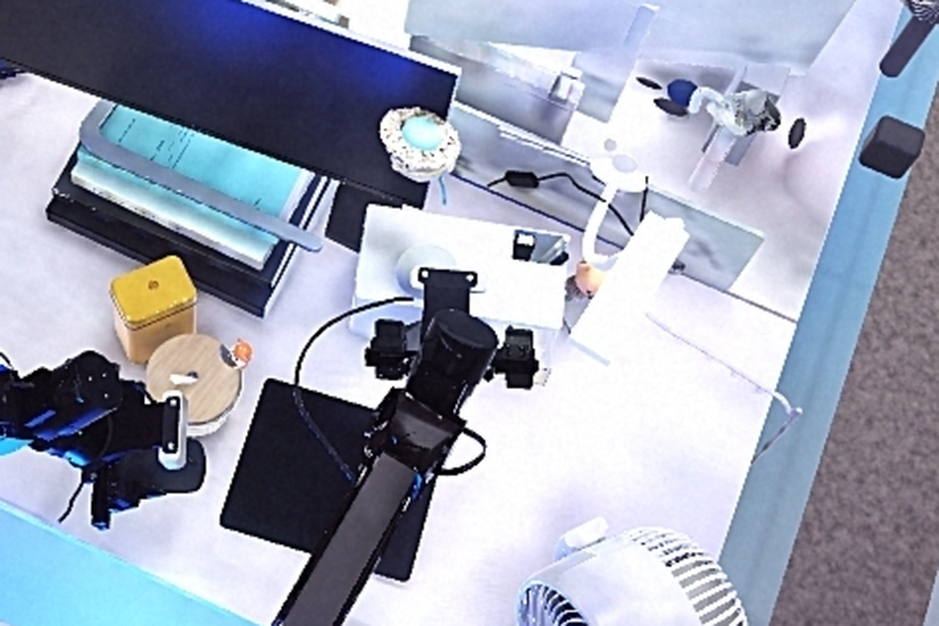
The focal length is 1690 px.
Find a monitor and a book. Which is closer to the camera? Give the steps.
Monitor: at (207, 54), depth ≈ 171.8 cm
Book: at (129, 197), depth ≈ 194.0 cm
Depths: 171.8 < 194.0
Closer to the camera: monitor
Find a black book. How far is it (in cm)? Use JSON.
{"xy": [256, 294], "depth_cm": 194.4}
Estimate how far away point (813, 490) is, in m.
2.698
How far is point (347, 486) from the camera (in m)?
1.869
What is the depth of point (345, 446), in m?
1.890
